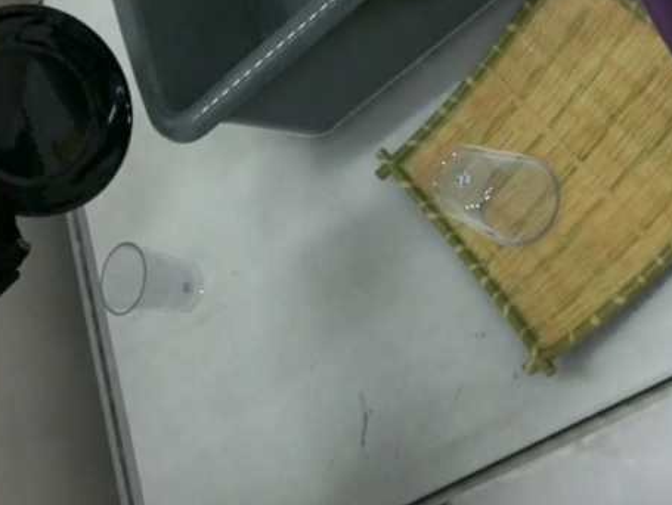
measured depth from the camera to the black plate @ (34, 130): 75.9 centimeters
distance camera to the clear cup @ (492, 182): 65.8 centimeters
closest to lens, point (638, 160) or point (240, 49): point (638, 160)
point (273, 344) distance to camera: 88.2 centimeters
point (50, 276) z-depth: 111.5 centimeters
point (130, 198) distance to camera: 104.6 centimeters
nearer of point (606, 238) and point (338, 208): point (606, 238)
